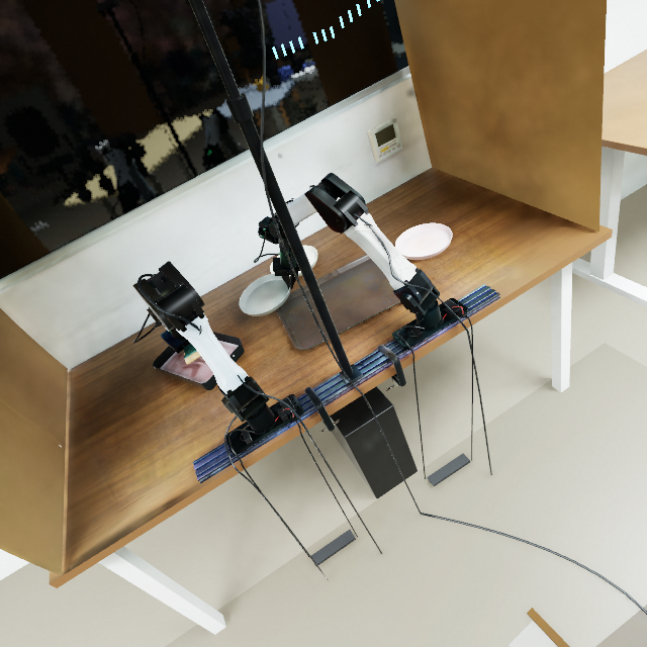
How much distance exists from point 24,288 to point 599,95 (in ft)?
5.551

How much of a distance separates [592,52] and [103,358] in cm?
168.2

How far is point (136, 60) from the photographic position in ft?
4.373

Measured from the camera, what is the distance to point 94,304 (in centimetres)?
159.2

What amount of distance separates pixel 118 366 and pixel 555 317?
150.2 centimetres

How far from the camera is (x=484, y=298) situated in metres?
1.225

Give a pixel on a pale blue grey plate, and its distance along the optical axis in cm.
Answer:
[270,296], 150.2 cm

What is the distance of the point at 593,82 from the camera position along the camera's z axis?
1.049 metres

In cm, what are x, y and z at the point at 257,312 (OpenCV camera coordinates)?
(-21.1, -3.4, 147.1)

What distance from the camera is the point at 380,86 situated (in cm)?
166.5

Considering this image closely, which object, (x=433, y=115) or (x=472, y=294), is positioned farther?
(x=433, y=115)

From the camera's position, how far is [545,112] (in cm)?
121.9

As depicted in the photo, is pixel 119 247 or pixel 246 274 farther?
pixel 246 274

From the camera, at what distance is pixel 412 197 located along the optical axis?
1765 millimetres

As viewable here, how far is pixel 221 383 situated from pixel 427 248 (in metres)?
0.819

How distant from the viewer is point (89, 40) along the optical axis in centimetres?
126.7

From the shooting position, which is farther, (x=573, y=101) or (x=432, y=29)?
(x=432, y=29)

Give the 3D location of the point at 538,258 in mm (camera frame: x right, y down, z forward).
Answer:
(603, -183, 1294)
